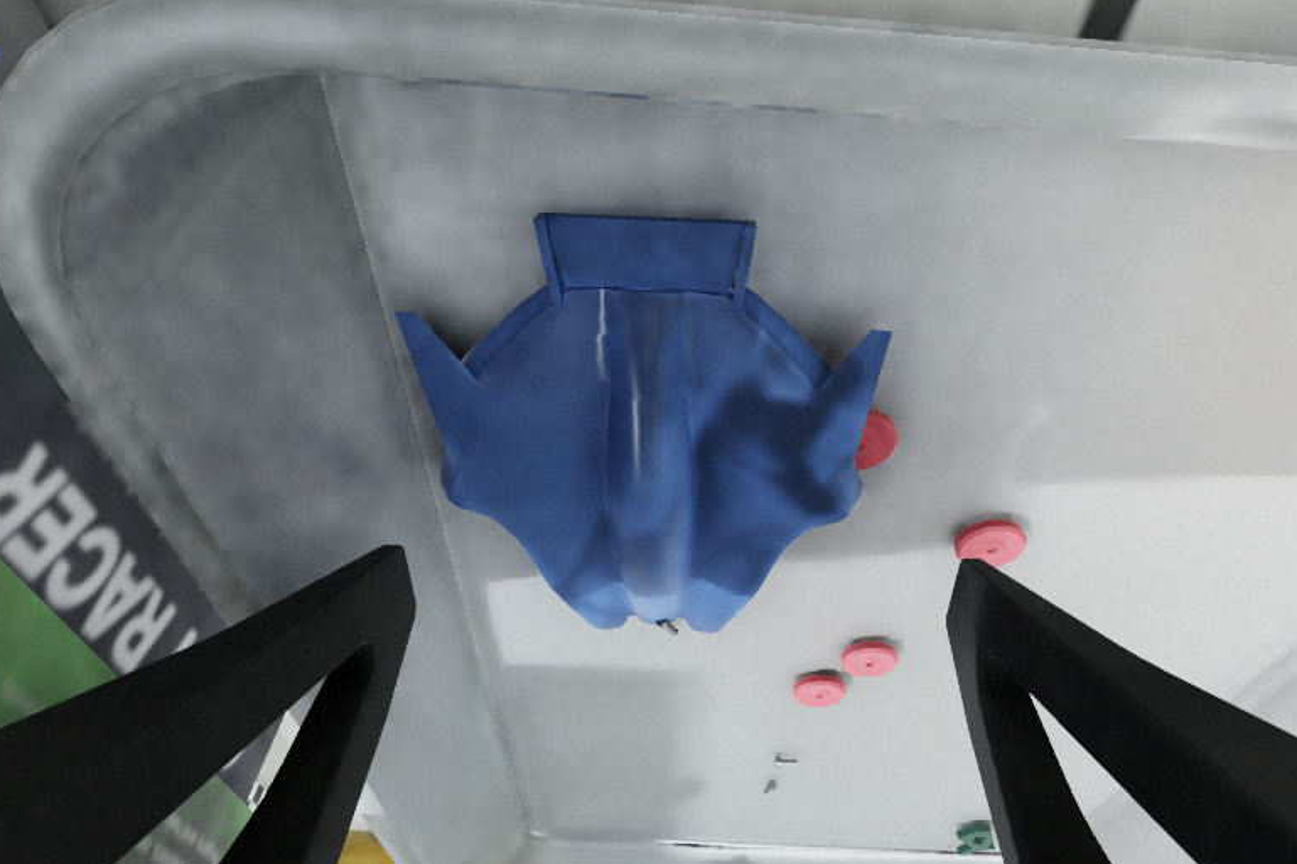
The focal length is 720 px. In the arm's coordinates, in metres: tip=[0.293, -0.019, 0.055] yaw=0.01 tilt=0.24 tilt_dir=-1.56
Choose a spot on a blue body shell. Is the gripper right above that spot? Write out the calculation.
Blue body shell: at (741, 427)
Where the gripper would land: (685, 514)
Gap right in the picture ≈ 0.008 m
Gap up in the picture ≈ 0.019 m
Picture right, in the arm's axes = (cos(yaw), sin(yaw)) = (cos(0.01), sin(0.01)) = (1.000, 0.010)
Picture up, in the arm's axes = (-sin(yaw), cos(yaw)) = (-0.010, 1.000)
Move = gap right × picture right + gap up × picture up = 0.008 × (1.000, 0.010) + 0.019 × (-0.010, 1.000) = (0.008, 0.019) m
Target = tip + move = (0.293, -0.019) + (0.008, 0.019) = (0.301, 0.000) m
Distance to move = √(0.008² + 0.019²) = 0.021 m
Lined up (within 0.02 m)? 0.021 ≥ 0.02, so no
